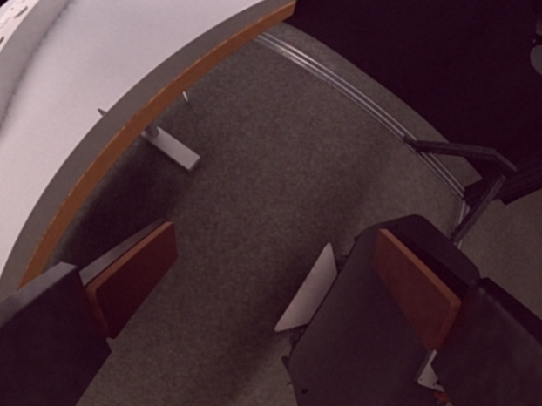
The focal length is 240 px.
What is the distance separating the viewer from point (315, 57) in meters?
0.992

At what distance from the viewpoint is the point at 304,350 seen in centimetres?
37.5

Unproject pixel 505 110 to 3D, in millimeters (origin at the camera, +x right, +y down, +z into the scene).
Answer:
(1036, -414, 646)

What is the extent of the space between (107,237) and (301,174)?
682 millimetres

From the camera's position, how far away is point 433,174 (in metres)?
0.918

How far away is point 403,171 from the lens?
889mm

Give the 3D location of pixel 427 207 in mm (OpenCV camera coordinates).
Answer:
(654, 19, 864)

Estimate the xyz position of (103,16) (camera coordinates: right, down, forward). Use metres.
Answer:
(-0.125, -0.138, 0.110)

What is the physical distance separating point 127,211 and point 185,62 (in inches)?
27.97

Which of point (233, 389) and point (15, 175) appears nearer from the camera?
point (15, 175)

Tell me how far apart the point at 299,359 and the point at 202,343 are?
38.3 cm

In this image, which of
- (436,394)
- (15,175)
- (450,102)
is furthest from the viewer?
(450,102)

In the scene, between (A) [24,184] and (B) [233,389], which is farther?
(B) [233,389]

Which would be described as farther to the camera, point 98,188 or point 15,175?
point 98,188

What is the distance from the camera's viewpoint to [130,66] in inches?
3.93

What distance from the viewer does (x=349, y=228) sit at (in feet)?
2.574

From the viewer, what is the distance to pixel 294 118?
2.852 ft

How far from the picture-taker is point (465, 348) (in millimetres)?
31

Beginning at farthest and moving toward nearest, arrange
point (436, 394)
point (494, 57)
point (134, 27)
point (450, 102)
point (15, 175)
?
1. point (450, 102)
2. point (494, 57)
3. point (436, 394)
4. point (134, 27)
5. point (15, 175)

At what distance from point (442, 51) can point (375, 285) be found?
0.976 metres

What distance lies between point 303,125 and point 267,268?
0.528 m

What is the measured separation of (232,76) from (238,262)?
72.2 cm

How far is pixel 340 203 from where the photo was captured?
31.63 inches
